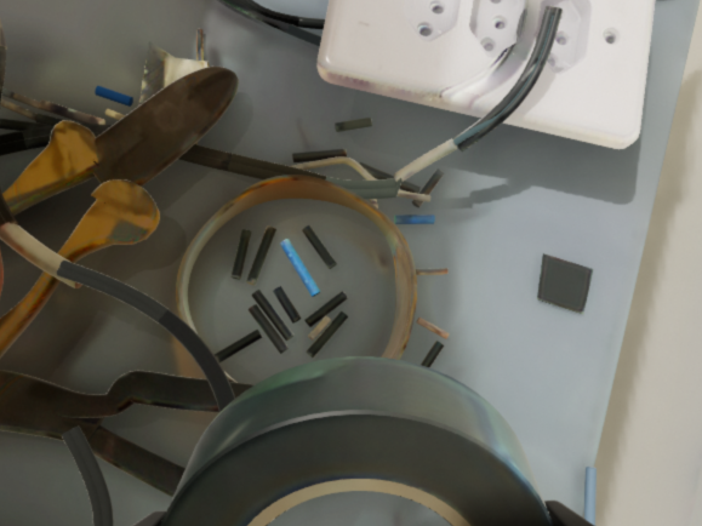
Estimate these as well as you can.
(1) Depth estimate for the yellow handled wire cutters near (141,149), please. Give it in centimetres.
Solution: 22.3 cm
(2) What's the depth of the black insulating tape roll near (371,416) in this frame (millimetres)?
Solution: 88 mm
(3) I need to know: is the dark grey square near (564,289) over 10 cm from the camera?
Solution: yes
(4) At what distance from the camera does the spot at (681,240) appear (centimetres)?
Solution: 61.6 cm
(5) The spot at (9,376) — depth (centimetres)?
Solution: 21.5 cm
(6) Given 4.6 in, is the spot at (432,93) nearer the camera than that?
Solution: no
